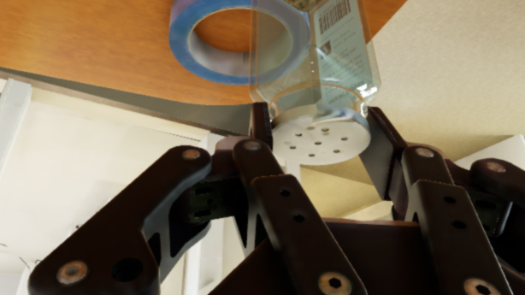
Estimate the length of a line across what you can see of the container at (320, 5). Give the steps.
Actual size: about 5.5 cm
Edges: (249, 59), (371, 34)
Size in pixels = sqrt((371 - 249)^2 + (59 - 34)^2) = 125 px
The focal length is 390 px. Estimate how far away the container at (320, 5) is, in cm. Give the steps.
Depth = focal length * actual size / size in pixels = 390 * 5.5 / 125 = 17.2 cm
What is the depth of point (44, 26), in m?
0.322
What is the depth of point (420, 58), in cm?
154.3
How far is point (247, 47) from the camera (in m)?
0.342
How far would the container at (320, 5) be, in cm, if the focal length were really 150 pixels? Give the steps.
Depth = focal length * actual size / size in pixels = 150 * 5.5 / 125 = 6.6 cm
